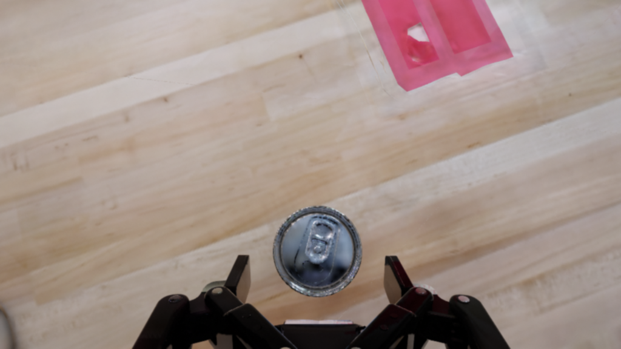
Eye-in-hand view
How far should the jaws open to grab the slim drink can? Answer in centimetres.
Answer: ~5.2cm.
